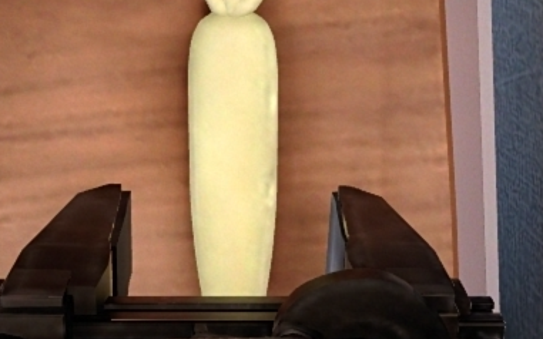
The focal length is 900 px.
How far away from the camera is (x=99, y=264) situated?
16.5cm

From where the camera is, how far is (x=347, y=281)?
147mm

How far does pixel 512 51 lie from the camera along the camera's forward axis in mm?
336

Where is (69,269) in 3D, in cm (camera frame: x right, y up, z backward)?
(-3.7, -1.8, -16.3)

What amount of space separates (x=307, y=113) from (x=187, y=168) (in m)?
0.03

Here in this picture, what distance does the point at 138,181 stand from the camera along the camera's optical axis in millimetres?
235

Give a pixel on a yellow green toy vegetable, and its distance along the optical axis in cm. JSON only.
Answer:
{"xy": [234, 191], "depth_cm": 22.0}

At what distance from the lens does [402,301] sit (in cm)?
14.9

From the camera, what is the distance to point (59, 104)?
0.23 meters

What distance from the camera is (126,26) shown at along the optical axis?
22.1 cm

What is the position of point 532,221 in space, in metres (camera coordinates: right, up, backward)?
(0.099, -0.020, -0.347)

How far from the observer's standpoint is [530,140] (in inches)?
13.20

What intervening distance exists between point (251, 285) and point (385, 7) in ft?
0.25

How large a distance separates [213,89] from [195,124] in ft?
0.03
